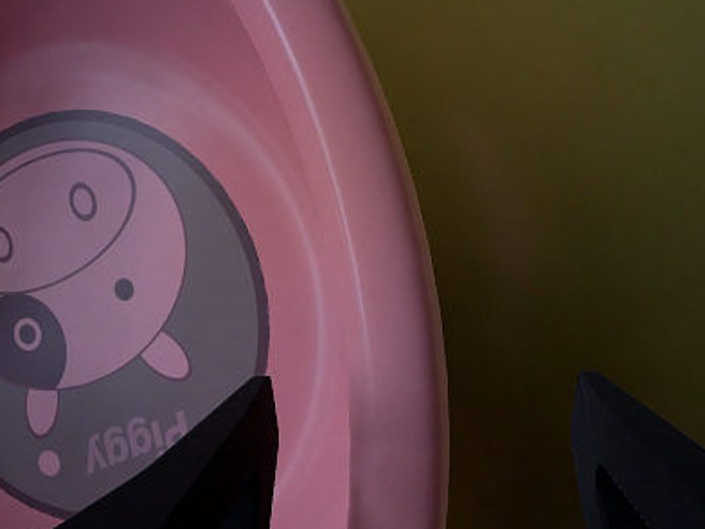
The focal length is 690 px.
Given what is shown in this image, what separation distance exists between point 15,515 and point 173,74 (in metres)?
0.184

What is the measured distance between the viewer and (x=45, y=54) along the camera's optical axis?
264mm

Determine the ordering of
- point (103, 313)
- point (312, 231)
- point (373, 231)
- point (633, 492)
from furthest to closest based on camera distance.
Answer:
1. point (103, 313)
2. point (312, 231)
3. point (373, 231)
4. point (633, 492)

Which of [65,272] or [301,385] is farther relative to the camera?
[65,272]

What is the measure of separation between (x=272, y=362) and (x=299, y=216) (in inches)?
2.05

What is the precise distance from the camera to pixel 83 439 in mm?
271

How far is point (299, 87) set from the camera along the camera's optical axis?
0.350 feet

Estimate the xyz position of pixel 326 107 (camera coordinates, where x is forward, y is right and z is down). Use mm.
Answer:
(106, -4, -24)

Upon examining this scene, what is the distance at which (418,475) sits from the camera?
10.6 cm

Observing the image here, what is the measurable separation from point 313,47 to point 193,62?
0.150m

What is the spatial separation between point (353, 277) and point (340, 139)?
0.84 inches

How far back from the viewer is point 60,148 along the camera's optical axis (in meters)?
0.265

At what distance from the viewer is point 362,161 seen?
0.105 metres

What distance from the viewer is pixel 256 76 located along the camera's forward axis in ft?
0.752

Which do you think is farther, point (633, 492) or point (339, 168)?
point (339, 168)

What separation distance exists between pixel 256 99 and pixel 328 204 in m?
0.138

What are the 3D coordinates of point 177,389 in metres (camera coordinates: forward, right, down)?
(0.256, -0.064, 0.046)

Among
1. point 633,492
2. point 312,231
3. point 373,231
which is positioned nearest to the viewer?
point 633,492

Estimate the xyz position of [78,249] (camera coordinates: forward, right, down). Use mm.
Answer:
(266, -103, -6)

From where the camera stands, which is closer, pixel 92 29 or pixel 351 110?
pixel 351 110

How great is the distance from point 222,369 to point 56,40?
13.6 centimetres

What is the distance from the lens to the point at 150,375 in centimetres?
26.0

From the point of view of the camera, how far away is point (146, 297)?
0.846ft
